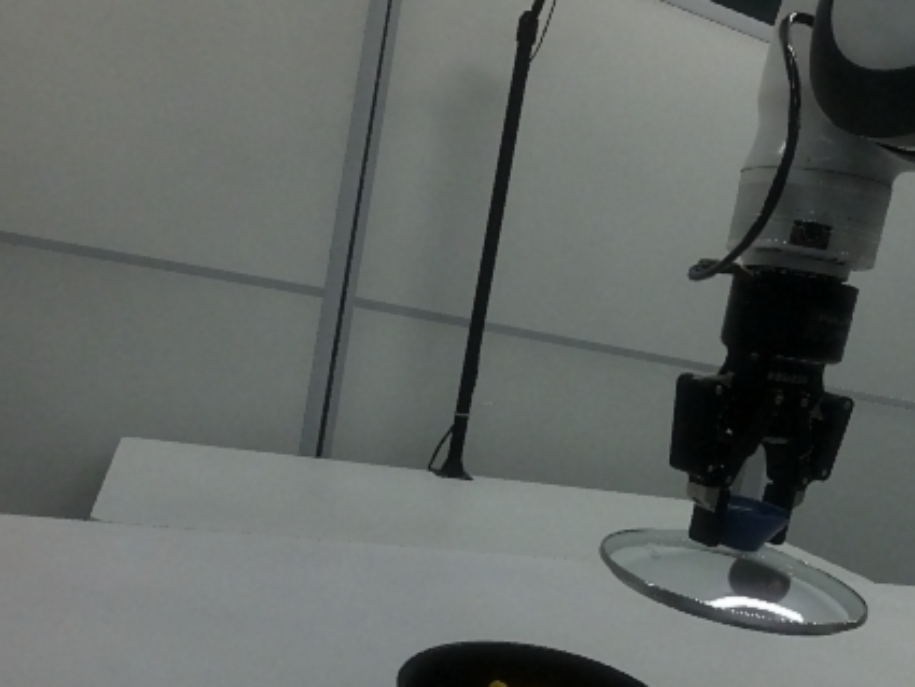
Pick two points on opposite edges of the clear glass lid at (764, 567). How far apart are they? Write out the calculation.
Actual span ≈ 15.8 cm
Edge pixels: (620, 531), (854, 590)
Span in pixels = sqrt((854 - 620)^2 + (590 - 531)^2) = 241 px
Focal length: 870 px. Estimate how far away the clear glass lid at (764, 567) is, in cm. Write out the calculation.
Depth = focal length * actual span / span in pixels = 870 * 15.8 / 241 = 57.0 cm
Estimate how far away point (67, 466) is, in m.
1.515
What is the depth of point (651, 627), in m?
0.979
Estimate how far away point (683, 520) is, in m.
1.712
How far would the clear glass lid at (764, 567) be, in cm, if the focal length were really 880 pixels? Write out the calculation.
Depth = focal length * actual span / span in pixels = 880 * 15.8 / 241 = 57.7 cm
